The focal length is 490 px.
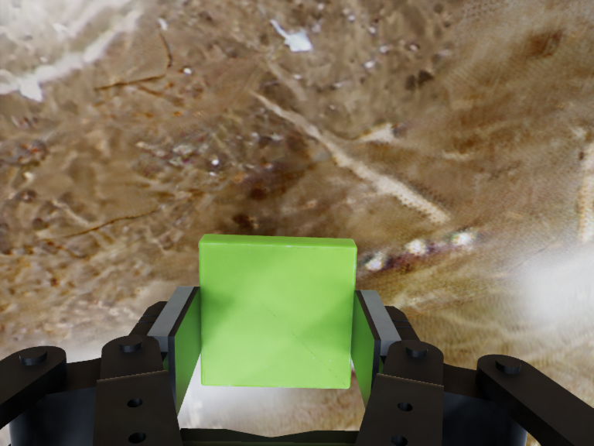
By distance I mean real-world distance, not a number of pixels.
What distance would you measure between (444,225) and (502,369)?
0.285ft

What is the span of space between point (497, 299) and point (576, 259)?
0.033m

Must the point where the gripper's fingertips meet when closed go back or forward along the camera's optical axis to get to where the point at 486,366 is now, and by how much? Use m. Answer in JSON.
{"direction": "back", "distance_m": 0.046}

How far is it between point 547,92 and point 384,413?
143 mm

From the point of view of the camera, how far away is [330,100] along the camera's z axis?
172mm

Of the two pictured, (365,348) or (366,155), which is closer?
(365,348)

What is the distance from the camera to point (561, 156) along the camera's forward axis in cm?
17.7

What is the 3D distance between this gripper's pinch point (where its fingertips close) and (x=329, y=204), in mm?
52

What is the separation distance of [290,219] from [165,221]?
0.046m

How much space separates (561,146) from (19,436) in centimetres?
18.5

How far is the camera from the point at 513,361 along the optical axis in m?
0.103

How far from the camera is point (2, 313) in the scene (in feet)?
0.614

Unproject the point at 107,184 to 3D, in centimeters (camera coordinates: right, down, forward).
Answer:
(-6.9, -1.4, 17.7)

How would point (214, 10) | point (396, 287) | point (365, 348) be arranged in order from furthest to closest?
point (396, 287) → point (214, 10) → point (365, 348)

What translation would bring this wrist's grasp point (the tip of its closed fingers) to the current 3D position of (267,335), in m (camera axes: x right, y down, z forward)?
(-0.003, 0.005, 0.003)

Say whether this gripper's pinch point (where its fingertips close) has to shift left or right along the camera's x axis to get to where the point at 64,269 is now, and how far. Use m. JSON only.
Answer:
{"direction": "left", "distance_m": 0.082}

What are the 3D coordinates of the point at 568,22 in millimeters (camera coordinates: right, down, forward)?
(93, -69, 168)

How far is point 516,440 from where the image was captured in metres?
0.101

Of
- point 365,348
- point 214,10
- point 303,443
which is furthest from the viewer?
point 214,10

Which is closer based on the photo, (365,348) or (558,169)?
(365,348)

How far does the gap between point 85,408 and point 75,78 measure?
116 mm

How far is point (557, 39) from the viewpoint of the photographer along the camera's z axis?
169mm

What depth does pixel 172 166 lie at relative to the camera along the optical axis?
176 millimetres

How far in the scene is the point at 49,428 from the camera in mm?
99

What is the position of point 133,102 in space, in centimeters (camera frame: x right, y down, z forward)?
(-5.7, -4.2, 17.1)

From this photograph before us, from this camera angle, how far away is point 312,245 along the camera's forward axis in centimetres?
14.7

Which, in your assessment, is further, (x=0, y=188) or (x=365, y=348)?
(x=0, y=188)
